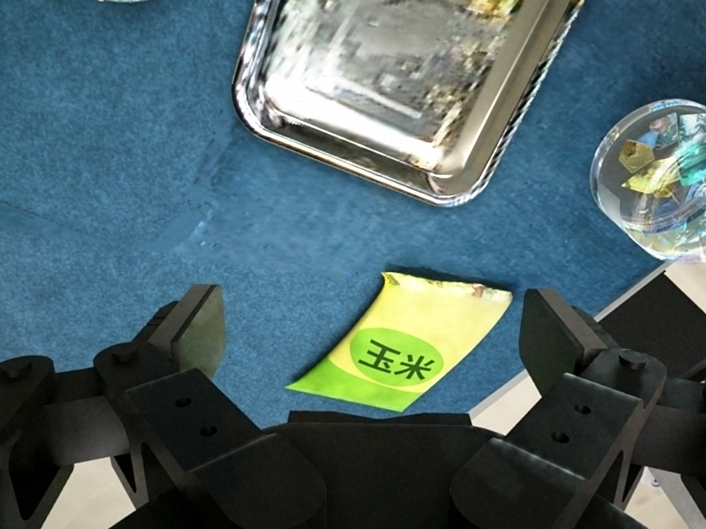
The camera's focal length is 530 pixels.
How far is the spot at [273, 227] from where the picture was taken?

42.7 centimeters

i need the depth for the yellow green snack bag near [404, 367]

46.1 centimeters

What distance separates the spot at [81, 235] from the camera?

42.7 centimeters

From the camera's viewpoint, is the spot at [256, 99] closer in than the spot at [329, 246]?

yes

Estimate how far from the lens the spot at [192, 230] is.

42.7 centimeters

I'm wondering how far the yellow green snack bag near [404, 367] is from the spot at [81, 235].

28.7 centimeters

